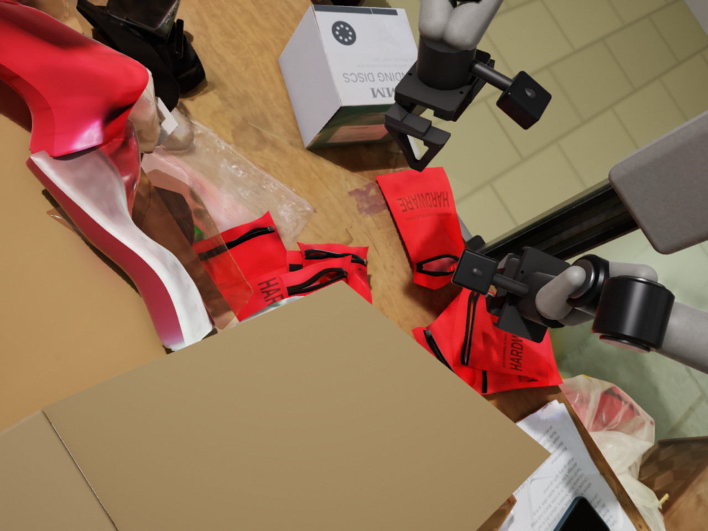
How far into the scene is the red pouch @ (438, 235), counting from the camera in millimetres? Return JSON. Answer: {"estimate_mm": 1016}
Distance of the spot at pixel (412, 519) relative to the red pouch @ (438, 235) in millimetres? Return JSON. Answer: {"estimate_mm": 650}
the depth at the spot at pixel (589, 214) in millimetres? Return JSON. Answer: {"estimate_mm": 1298}
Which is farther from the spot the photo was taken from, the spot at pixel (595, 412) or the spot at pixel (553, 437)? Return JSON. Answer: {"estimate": "spot at pixel (595, 412)"}
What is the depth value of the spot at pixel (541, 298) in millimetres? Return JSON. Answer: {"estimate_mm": 723}
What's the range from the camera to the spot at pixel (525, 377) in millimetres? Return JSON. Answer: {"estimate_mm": 1027}
